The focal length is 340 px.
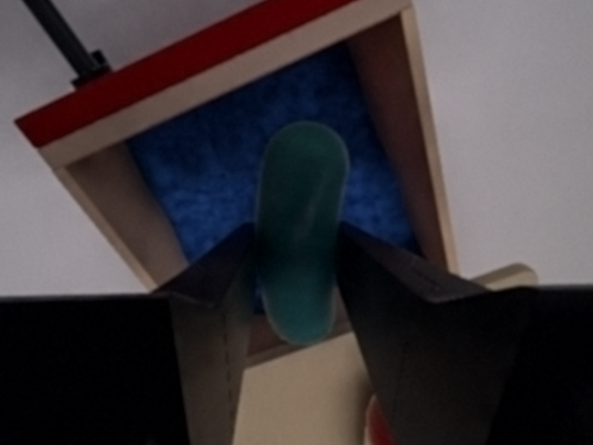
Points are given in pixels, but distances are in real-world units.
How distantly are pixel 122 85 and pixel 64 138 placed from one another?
0.074 ft

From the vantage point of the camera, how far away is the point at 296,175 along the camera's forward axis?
81 mm

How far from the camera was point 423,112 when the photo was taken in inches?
4.00

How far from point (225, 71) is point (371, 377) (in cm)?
8.5

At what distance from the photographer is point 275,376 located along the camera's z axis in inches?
5.56

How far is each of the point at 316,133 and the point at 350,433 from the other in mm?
155

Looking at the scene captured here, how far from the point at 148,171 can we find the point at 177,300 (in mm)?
110

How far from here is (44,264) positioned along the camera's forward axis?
0.677 ft

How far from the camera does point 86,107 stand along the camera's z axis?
82 millimetres

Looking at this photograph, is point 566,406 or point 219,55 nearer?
point 566,406

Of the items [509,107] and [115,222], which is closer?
[115,222]

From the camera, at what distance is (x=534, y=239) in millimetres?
278

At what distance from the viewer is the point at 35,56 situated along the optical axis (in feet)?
0.48

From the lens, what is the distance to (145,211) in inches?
5.05

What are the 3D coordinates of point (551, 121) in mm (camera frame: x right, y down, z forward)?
(161, -65, 225)

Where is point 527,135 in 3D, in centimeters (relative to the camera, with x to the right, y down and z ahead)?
(14.7, -5.7, 22.7)

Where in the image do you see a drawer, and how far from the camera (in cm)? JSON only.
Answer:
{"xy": [91, 142], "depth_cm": 8.6}

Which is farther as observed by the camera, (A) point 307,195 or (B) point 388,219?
(B) point 388,219

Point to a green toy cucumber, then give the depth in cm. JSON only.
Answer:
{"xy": [290, 264], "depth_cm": 9.1}
